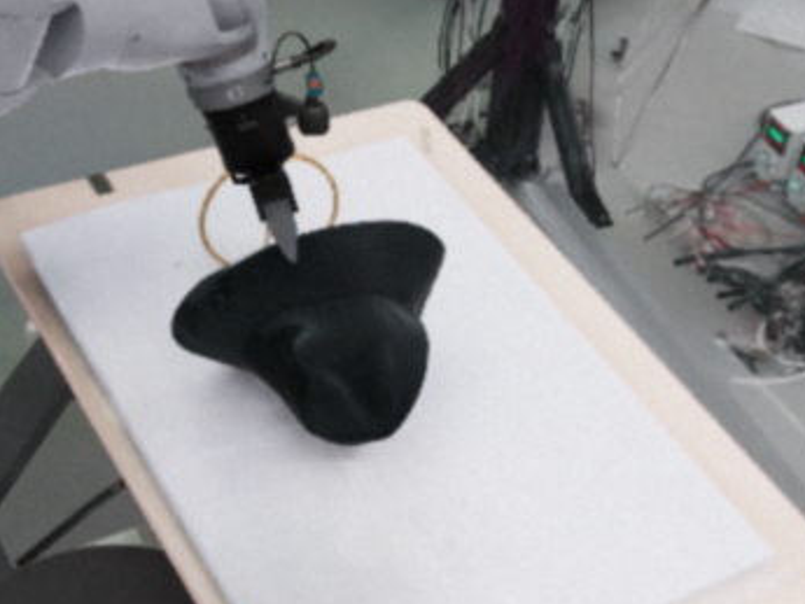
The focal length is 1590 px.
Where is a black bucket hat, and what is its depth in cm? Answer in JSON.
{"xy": [299, 334], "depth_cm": 153.8}
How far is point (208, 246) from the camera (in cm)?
178.3
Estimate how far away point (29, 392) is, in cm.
231.6
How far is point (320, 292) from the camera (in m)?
1.54
